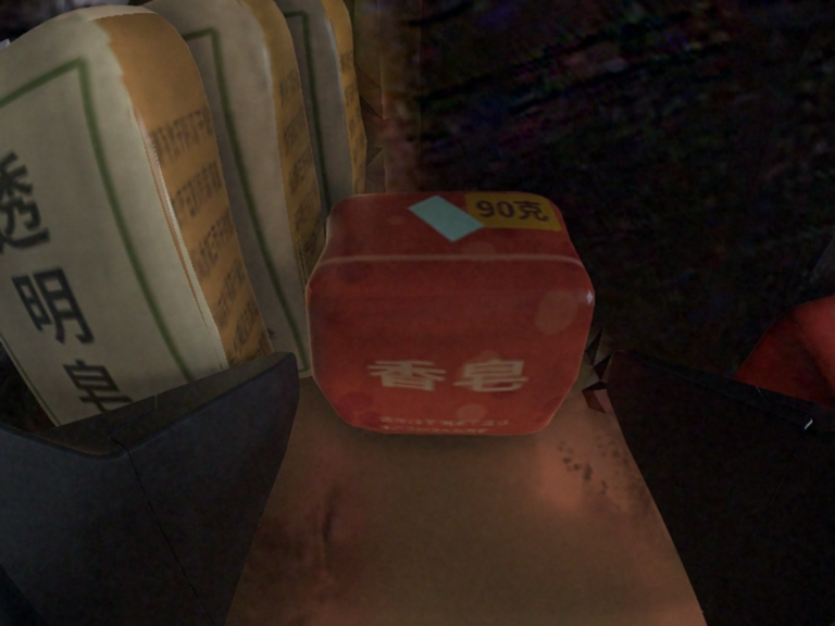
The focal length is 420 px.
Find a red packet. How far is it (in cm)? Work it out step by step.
Pixel: (463, 303)
Edges: (306, 313), (592, 313)
Apparent span = 592 − 306 = 286 px
True span ≈ 6.2 cm
Depth = focal length × true span / apparent span = 420 × 6.2 / 286 = 9.1 cm
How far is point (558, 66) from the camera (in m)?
0.10
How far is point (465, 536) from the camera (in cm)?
10.1
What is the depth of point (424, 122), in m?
0.14
